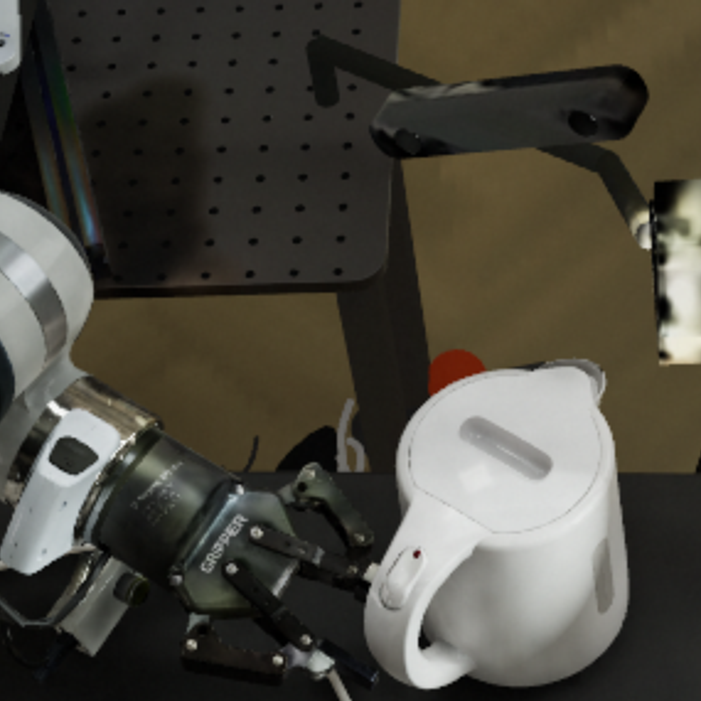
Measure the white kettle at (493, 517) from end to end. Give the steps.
Physical size ~ 19.3 cm
Endpoints: (490, 371), (497, 685)
Size in pixels = sqrt((497 - 490)**2 + (685 - 371)**2) = 314 px
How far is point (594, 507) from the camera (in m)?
1.083
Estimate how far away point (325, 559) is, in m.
1.108
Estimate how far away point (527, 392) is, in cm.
112.1
